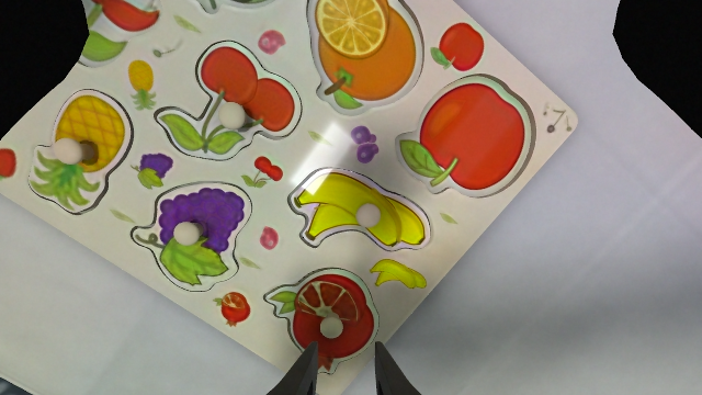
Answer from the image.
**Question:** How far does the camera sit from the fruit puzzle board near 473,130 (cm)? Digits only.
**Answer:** 12.4

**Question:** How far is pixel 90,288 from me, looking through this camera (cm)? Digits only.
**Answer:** 14.1

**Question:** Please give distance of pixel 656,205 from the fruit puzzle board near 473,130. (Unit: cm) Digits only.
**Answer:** 12.5

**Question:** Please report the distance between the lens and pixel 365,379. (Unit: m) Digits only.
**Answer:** 0.155

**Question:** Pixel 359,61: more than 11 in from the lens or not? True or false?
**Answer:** false

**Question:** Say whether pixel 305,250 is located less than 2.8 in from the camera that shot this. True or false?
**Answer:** false

